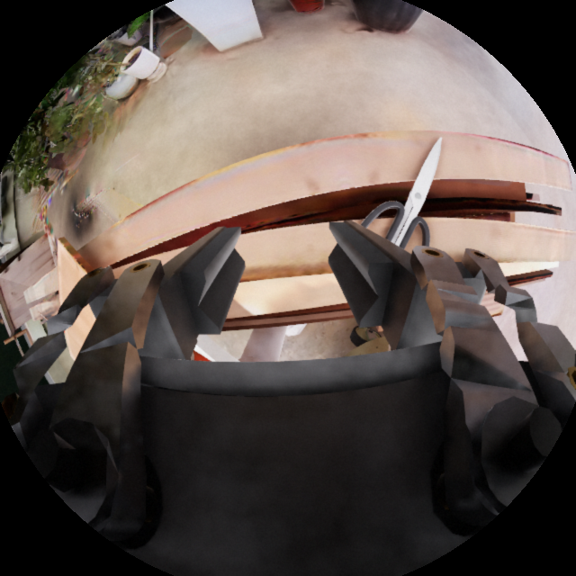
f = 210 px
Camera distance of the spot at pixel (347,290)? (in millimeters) ~76 mm
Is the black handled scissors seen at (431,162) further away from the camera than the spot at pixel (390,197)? No
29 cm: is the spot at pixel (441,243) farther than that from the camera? No
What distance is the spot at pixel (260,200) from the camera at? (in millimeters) ~228 mm
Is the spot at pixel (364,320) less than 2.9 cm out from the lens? No
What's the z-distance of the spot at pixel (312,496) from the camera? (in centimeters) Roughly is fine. ~1 cm
